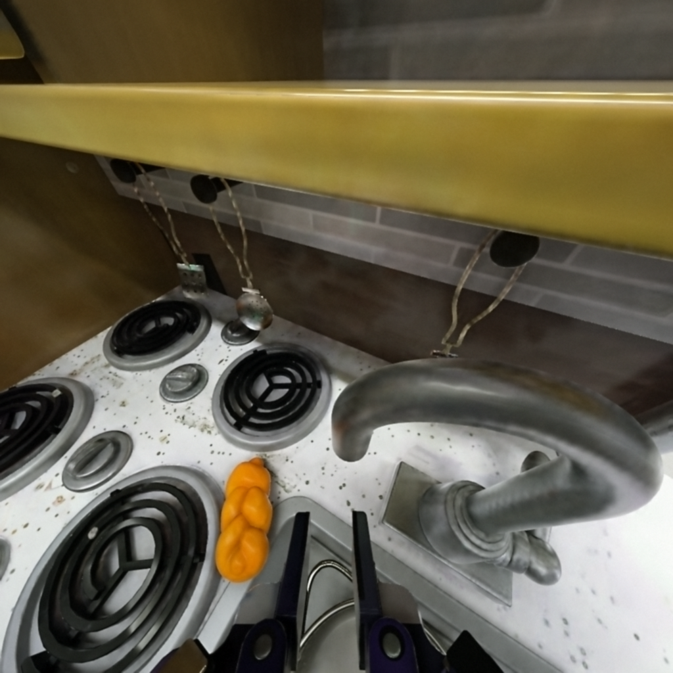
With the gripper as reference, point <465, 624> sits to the right.
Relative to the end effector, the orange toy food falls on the left.
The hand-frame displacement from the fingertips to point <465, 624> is 0.089 m right, 0.107 m down and 0.037 m forward.
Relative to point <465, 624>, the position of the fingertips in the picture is higher.
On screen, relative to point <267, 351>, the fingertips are lower.
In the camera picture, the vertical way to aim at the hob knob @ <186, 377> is up.
